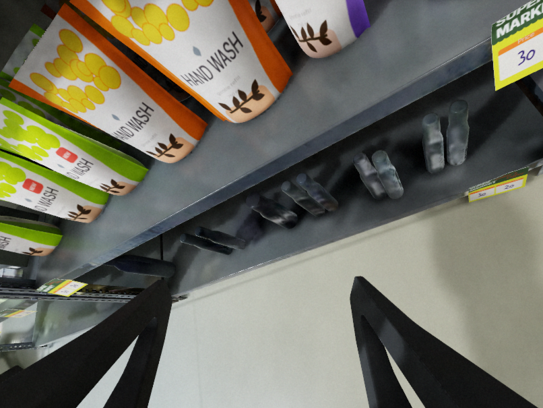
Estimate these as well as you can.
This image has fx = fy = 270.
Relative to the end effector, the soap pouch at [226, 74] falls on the left.
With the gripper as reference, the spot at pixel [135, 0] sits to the left.
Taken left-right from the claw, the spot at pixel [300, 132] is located 0.039 metres to the right.
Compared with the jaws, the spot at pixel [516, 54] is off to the right.
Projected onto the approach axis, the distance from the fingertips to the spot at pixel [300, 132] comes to 0.282 metres.
